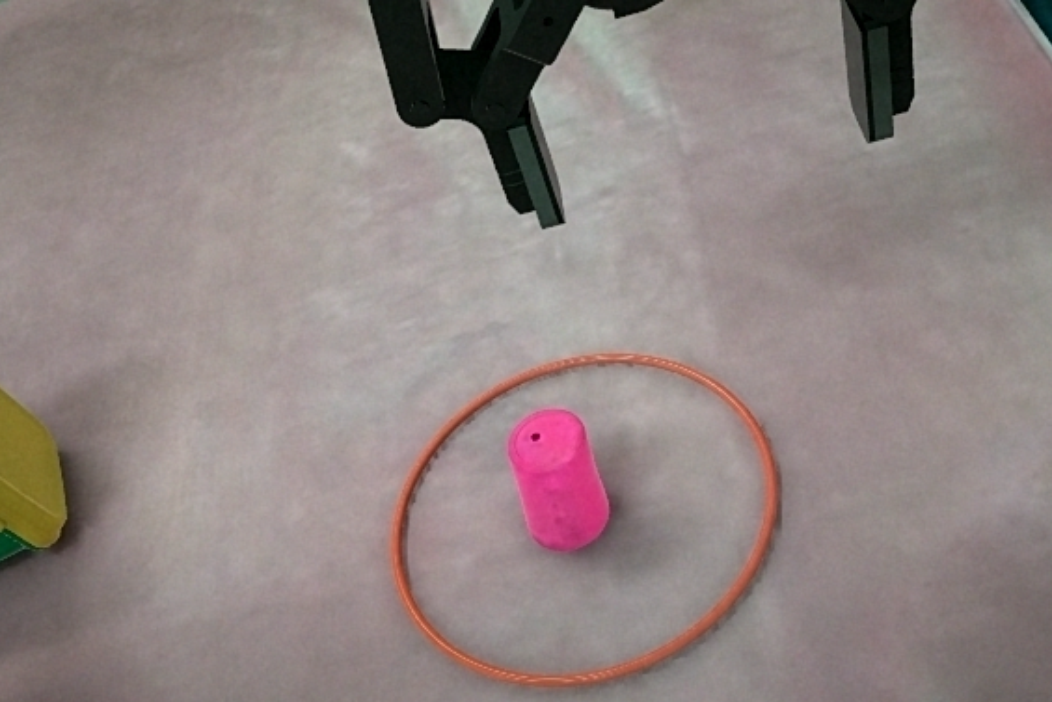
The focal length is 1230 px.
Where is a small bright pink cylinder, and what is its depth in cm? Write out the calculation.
Position in the image: (540, 457)
Opposite edges: (535, 411), (578, 547)
Apparent size = √((578 − 535)² + (547 − 411)²) = 143 px
True size ≈ 5.2 cm
Distance from the camera = focal length × true size ÷ apparent size = 1230 × 5.2 ÷ 143 = 44.7 cm
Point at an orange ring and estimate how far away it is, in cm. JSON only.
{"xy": [702, 628], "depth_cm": 40.3}
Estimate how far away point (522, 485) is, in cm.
42.2
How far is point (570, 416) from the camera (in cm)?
42.2
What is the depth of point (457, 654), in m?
0.42
